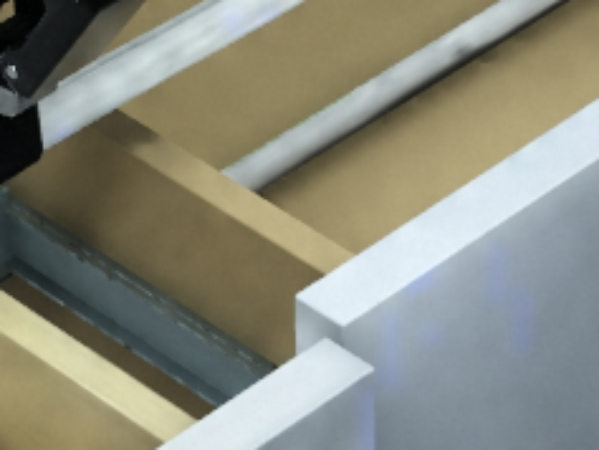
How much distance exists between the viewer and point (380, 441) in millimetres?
1188

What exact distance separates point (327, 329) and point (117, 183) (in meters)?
0.127

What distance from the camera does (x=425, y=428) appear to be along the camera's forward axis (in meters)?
1.202

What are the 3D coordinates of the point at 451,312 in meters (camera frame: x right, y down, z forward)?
(0.042, 0.024, 1.184)

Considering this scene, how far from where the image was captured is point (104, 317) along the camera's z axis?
4.245 ft

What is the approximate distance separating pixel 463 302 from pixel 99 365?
102 millimetres

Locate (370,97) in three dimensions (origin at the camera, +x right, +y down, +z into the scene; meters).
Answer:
(0.023, -0.041, 1.385)

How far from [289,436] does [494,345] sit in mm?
107

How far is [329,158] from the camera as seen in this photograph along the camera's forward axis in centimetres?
137.9

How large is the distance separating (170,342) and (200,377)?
0.014 m

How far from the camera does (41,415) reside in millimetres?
1188

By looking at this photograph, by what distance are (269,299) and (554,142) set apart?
94mm

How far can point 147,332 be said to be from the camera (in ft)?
4.205

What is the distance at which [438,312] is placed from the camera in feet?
3.870

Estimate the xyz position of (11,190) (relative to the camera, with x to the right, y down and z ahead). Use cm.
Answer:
(-8.7, -1.0, 130.4)

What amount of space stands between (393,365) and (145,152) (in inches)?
4.55

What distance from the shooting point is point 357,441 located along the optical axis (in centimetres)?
114.6

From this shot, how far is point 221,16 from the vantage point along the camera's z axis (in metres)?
1.236
